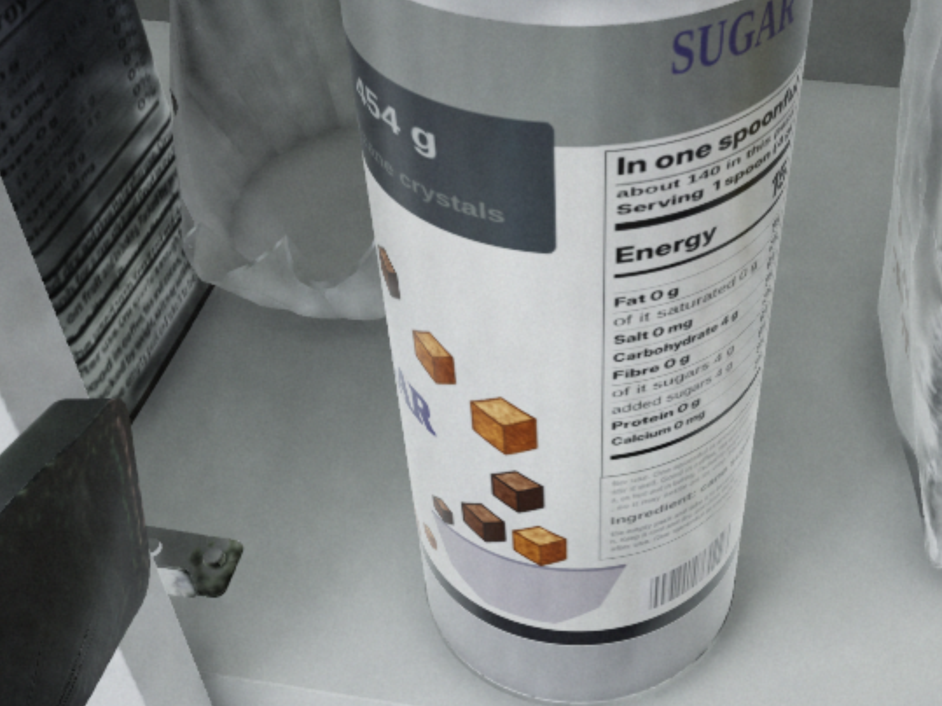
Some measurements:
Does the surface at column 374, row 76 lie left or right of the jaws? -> left
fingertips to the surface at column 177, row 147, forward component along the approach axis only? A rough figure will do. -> 9 inches
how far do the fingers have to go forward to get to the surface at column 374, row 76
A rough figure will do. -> 3 inches
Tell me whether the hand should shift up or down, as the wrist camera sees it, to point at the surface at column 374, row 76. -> up
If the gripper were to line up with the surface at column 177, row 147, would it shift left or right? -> left
